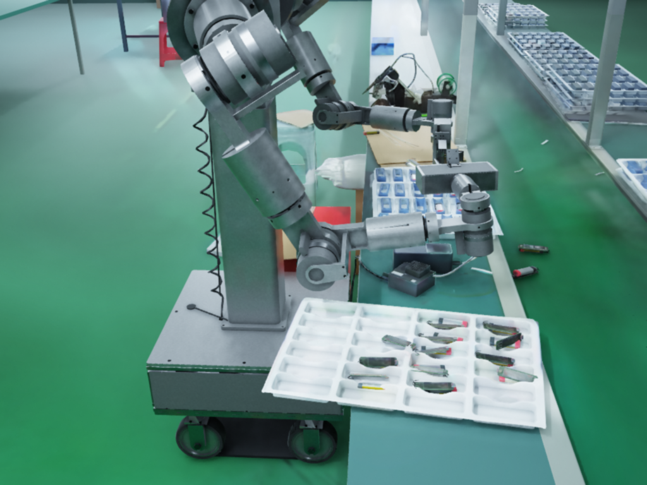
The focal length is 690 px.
Tell me the distance from the viewpoint to the module @ (510,343).
(A) 1.3 m (B) 2.5 m
Answer: A
Estimate the real-world distance between point (452,290) and the stacked filled trays @ (574,79).
(A) 1.7 m (B) 0.9 m
Answer: A
Determine whether point (452,290) or the stacked filled trays @ (574,79) is closer to the camera.
(A) point (452,290) (B) the stacked filled trays @ (574,79)
Answer: A
How far into the scene is point (518,362), counting from the camera?
(A) 0.4 m (B) 1.2 m (C) 0.7 m
Answer: B
Is point (464,422) more remote from the camera than point (564,202)?
(A) No (B) Yes
Answer: A
